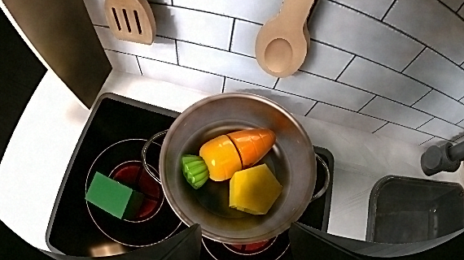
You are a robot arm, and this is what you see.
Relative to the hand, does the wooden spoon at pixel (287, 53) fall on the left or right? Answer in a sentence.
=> Horizontally, the wooden spoon at pixel (287, 53) is offset from the gripper to the right.
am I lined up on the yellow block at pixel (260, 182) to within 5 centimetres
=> Yes
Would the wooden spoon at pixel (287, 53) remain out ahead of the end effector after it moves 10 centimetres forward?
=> No
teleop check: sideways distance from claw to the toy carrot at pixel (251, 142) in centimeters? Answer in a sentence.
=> The lateral offset of the toy carrot at pixel (251, 142) from the gripper fingertips is 0.9 centimetres right.
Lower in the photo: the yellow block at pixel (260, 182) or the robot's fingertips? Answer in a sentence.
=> In the photo, the robot's fingertips appear lower than the yellow block at pixel (260, 182).
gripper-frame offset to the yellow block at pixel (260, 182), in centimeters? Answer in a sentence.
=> Using the gripper's own axes, the move from the fingertips to the yellow block at pixel (260, 182) is 1.4 centimetres right, 1.8 centimetres down and 5.7 centimetres forward.
